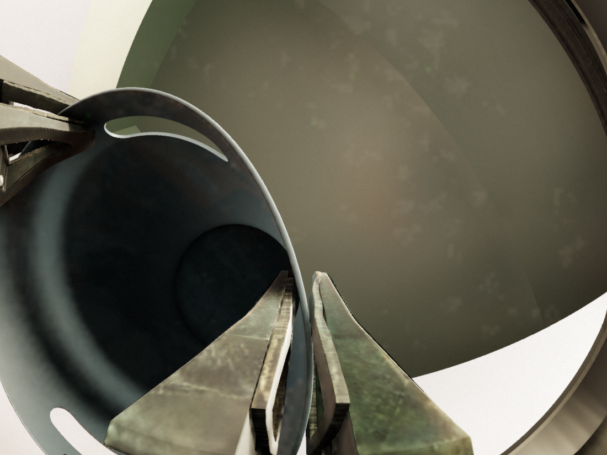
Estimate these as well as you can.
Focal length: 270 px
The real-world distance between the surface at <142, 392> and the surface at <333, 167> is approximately 1.9 m.
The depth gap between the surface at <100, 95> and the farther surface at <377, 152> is 1.7 m.
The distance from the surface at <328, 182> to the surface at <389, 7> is 1.4 m.
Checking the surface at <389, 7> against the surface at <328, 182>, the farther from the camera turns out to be the surface at <328, 182>.
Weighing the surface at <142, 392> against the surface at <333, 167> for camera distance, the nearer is the surface at <142, 392>.
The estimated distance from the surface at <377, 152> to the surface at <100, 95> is 1.8 m.
